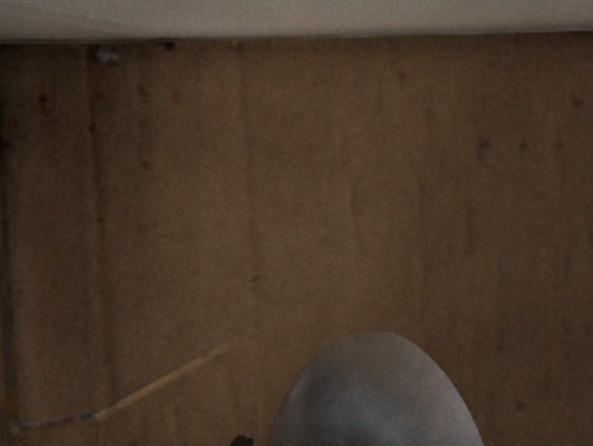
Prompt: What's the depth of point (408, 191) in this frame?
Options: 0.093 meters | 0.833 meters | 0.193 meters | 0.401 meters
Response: 0.193 meters

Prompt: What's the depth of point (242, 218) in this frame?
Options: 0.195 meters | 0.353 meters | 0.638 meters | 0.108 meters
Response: 0.195 meters

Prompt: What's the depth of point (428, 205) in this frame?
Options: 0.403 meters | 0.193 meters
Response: 0.193 meters

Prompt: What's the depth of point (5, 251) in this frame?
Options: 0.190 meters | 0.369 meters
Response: 0.190 meters

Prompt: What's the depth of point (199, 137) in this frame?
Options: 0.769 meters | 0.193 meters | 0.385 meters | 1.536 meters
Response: 0.193 meters

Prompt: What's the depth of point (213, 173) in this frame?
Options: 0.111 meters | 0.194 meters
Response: 0.194 meters

